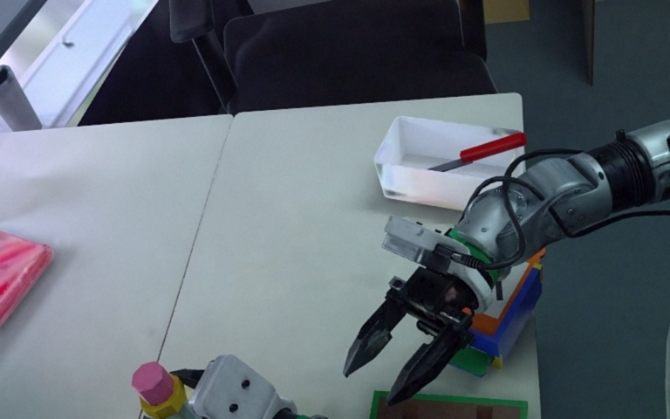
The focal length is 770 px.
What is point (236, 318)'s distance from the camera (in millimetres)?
847

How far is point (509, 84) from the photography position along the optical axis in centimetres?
225.3

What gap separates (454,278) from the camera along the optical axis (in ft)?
1.999

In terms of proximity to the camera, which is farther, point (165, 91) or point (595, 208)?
point (165, 91)

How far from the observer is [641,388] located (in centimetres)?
154.7

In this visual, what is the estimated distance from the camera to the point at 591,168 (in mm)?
641

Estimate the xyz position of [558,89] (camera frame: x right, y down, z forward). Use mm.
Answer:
(635, -340, 2194)

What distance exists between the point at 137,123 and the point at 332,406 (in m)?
0.568

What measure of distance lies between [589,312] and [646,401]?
232 millimetres

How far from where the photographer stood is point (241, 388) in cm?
56.5

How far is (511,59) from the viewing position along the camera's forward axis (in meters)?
2.326

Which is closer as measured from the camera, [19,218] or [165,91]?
[19,218]

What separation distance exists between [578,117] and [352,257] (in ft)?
4.663

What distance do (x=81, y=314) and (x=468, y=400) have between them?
46.3 cm

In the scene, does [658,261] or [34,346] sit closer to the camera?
[34,346]

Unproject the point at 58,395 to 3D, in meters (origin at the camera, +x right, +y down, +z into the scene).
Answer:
(-0.295, 0.199, 0.826)

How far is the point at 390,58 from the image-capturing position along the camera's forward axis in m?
1.610
